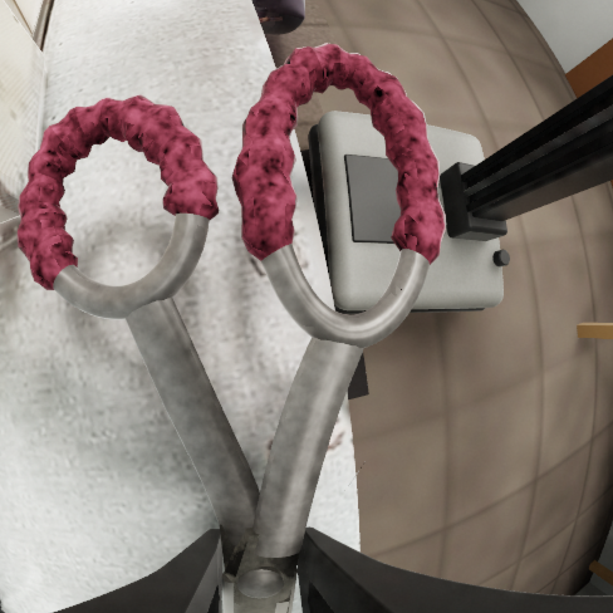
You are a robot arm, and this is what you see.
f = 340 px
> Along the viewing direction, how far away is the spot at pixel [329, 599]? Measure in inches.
It's about 1.6 inches away.
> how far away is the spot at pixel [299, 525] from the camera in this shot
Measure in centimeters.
That's 6.0 centimeters.
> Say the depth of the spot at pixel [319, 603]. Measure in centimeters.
About 5.2 centimeters from the camera.
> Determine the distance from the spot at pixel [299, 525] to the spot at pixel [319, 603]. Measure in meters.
About 0.019 meters apart.
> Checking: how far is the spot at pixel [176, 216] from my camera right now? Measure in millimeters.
It's about 57 millimeters away.
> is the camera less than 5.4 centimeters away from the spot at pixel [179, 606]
yes
